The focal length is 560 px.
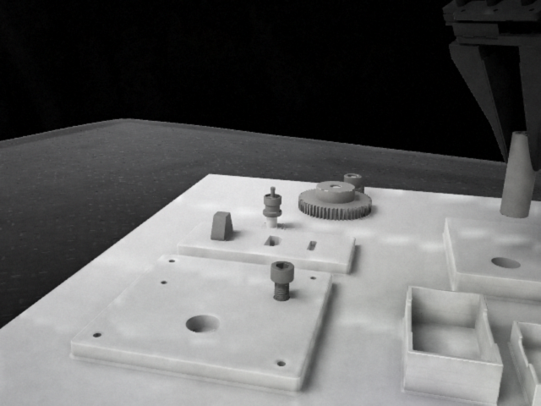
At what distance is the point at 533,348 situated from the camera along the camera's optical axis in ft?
0.910

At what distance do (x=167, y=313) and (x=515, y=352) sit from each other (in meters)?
0.173

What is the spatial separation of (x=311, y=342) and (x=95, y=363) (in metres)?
0.102

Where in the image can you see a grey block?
[226,224]

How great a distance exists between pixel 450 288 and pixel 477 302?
51mm

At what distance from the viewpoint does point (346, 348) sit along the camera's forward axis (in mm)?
275

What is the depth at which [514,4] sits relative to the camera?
27.5 centimetres

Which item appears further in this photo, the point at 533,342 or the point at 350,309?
the point at 350,309

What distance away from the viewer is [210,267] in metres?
0.342

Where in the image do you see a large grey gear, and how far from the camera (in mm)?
(338, 200), 463 mm

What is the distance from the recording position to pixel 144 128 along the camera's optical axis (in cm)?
85.9

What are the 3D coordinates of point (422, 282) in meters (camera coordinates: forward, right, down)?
(0.348, 0.095, 0.050)

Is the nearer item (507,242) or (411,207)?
(507,242)

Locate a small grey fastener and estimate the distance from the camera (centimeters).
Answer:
[280,275], 29.6 centimeters

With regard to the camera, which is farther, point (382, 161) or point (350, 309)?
point (382, 161)

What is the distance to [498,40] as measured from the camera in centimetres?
28.3

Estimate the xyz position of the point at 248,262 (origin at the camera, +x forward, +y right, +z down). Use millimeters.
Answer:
(368, -15, 39)

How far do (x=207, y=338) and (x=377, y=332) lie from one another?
0.089 m

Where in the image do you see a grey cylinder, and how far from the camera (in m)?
(519, 150), 0.318 m

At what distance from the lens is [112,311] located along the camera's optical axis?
0.288m

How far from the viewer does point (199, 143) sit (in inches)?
29.90
